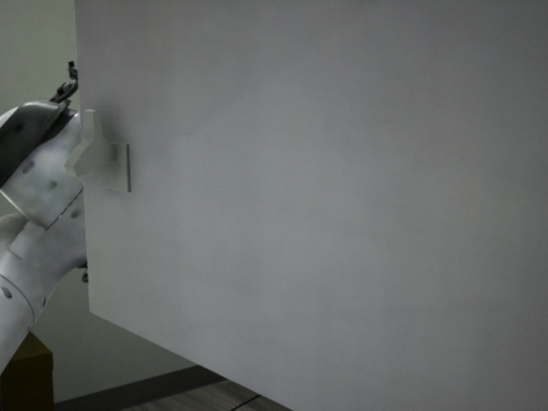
measured depth of the point at (521,67) = 20.5 cm
the point at (517,72) z-depth = 20.6 cm
estimated 3D distance, the point at (438,249) to the point at (517,72) = 5.6 cm
the point at (395,364) distance from viewpoint = 25.2 cm
the point at (365,268) distance from the point at (117,147) = 15.5 cm
the point at (438,249) distance from lens = 23.3 cm
the point at (316,378) depth estimate = 28.1 cm
